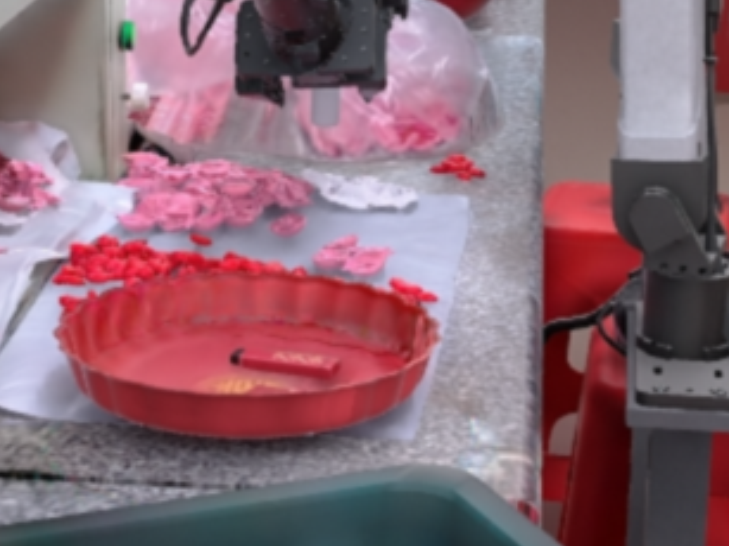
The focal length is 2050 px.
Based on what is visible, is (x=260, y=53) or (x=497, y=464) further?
(x=260, y=53)

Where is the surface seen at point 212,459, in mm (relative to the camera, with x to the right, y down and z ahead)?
(-94, 115, 1265)

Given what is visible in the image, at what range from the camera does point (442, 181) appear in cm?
193.1

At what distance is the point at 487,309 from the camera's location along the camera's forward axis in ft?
5.118

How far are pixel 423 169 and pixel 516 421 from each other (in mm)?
668

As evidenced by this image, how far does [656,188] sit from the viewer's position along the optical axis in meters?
1.372

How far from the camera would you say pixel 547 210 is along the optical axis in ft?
9.201

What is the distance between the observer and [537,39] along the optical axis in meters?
2.656

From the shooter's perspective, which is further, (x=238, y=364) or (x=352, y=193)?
(x=352, y=193)

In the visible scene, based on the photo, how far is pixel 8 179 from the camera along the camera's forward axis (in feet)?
5.716

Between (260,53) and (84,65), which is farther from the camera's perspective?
(84,65)

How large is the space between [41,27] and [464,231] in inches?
16.64

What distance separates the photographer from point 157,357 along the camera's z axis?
55.62 inches

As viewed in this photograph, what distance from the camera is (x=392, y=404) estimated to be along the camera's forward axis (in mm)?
1298

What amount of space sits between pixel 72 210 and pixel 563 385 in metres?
1.461

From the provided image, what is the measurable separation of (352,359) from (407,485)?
51.0 centimetres

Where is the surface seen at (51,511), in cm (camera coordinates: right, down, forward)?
(-18.1, 13.8, 118.4)
